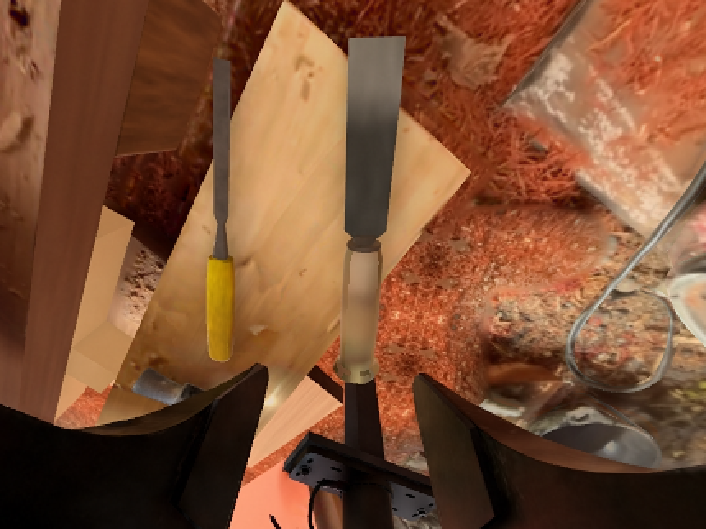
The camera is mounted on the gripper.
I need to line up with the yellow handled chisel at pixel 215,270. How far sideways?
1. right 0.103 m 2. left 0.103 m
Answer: 2
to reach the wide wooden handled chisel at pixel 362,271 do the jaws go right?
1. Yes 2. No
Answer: 1
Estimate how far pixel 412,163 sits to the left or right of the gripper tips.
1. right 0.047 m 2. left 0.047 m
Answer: 1
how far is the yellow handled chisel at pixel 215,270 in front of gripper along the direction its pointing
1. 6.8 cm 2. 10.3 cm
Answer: 2
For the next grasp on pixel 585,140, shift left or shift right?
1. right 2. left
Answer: 1
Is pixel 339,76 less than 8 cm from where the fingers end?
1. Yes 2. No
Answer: 2
